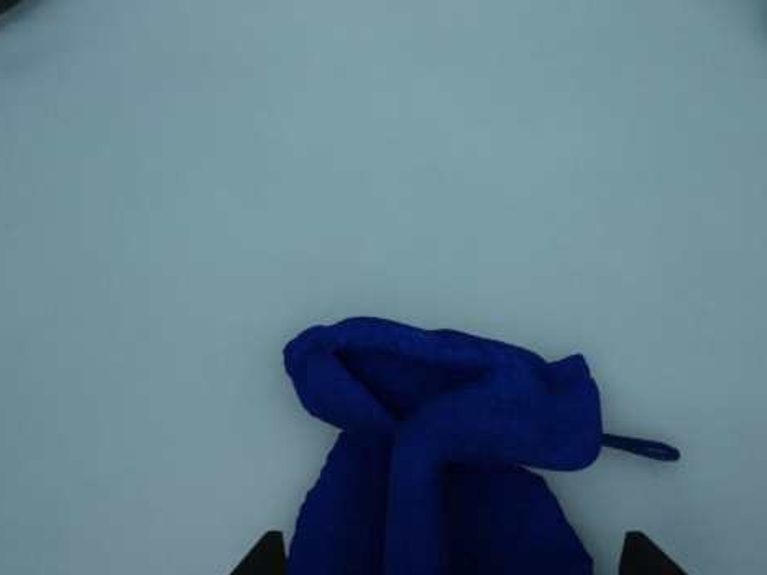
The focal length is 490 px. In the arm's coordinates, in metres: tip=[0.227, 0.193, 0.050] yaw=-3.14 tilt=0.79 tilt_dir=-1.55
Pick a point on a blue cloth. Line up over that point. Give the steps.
Blue cloth: at (444, 564)
Where the gripper would land: (446, 525)
Error right in the picture ≈ -0.001 m
Error up in the picture ≈ -0.010 m
Picture right, in the arm's axes = (cos(yaw), sin(yaw)) = (cos(-3.14), sin(-3.14)) = (-1.000, -0.002)
Picture up, in the arm's axes = (-sin(yaw), cos(yaw)) = (0.002, -1.000)
Move = error right * picture right + error up * picture up = -0.001 * (-1.000, -0.002) + (-0.010) * (0.002, -1.000) = (0.001, 0.010) m
New position = tip + move = (0.227, 0.193) + (0.001, 0.010) = (0.228, 0.203) m
Length of the move = sqrt(0.001^2 + 0.010^2) = 0.010 m
Lined up before moving (within 0.02 m)? 0.010 < 0.02, so yes
